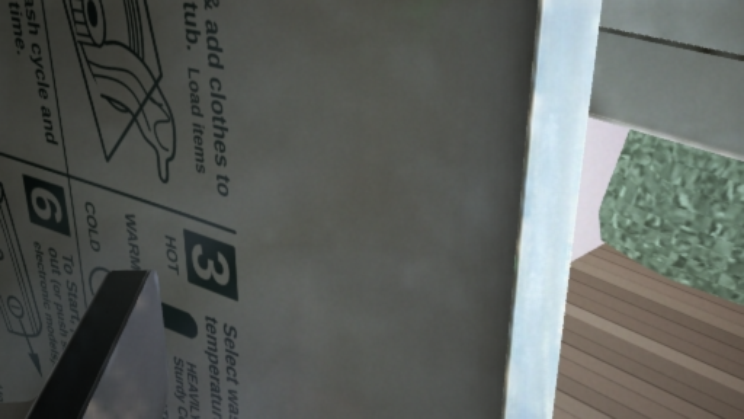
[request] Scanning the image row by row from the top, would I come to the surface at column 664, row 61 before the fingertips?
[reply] yep
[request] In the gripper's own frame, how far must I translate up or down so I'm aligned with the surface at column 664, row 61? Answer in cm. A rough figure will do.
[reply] down 5 centimeters
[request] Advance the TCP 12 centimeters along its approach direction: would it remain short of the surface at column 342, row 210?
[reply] nope
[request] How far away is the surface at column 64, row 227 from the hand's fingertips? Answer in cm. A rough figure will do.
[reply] 18 centimeters
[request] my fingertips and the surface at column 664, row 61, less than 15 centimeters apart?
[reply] nope
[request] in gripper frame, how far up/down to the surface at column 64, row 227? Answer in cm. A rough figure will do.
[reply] down 6 centimeters
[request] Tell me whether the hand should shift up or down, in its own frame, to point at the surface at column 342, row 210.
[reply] down
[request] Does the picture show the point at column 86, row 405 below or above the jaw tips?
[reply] below
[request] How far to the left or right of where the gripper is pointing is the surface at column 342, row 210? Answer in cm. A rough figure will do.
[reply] left 2 centimeters
